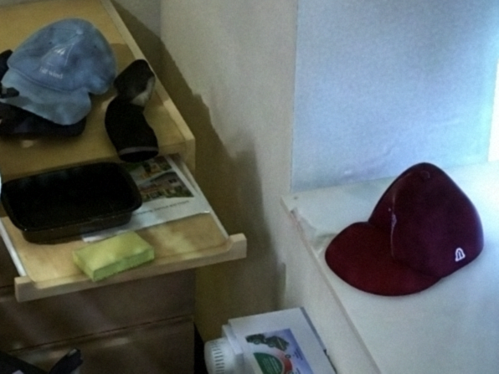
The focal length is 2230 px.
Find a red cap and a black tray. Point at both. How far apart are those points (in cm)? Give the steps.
Red cap: pixel (424, 222), depth ≈ 340.6 cm
Black tray: pixel (62, 215), depth ≈ 368.0 cm
Gap in the image plane ≈ 56.8 cm
Depth gap = 368.0 − 340.6 = 27.4 cm
Total distance = √(gap in the image plane² + depth gap²) = √(56.8² + 27.4²) = 63.1 cm
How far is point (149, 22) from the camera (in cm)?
429.5
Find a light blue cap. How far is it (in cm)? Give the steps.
Location: (74, 57)
Edges: (14, 50), (110, 86)
Apparent span = √((110 − 14)² + (86 − 50)²) = 103 px
True span ≈ 18.0 cm
Distance = focal length × true span / apparent span = 2230 × 18.0 / 103 = 389.7 cm
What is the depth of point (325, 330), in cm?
353.5
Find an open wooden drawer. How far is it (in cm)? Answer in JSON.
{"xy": [198, 233], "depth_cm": 365.1}
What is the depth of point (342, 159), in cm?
360.2
